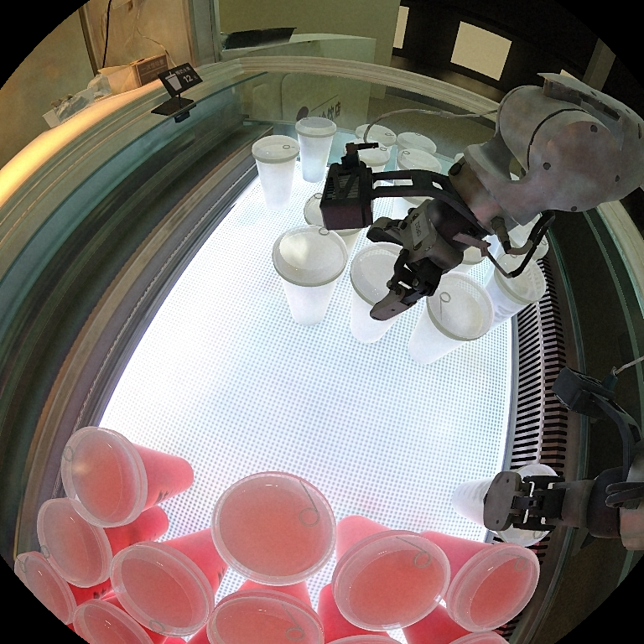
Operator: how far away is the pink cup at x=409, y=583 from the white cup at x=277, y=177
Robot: The direct distance between the white cup at x=277, y=177 and the pink cup at x=409, y=583 works out to 59.4cm.
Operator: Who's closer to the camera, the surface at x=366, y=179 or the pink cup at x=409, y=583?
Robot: Between the pink cup at x=409, y=583 and the surface at x=366, y=179, the nearer to the camera turns out to be the pink cup at x=409, y=583.
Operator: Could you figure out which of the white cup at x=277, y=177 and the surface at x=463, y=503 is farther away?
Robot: Of the white cup at x=277, y=177 and the surface at x=463, y=503, the camera is farther from the white cup at x=277, y=177.
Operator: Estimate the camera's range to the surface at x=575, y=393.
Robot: From where the picture was taken, the surface at x=575, y=393 is about 15.0cm away.
